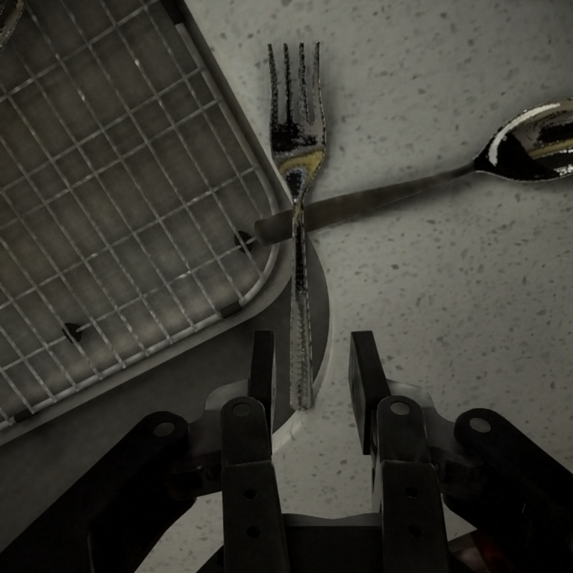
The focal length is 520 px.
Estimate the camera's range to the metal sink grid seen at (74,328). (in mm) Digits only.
495

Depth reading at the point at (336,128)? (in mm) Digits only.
232

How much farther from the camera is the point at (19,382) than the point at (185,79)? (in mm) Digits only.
117

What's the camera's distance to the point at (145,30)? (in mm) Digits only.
430

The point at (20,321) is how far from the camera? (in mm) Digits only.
517

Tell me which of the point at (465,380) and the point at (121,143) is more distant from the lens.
point at (121,143)

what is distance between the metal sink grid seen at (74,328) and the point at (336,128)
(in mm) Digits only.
361

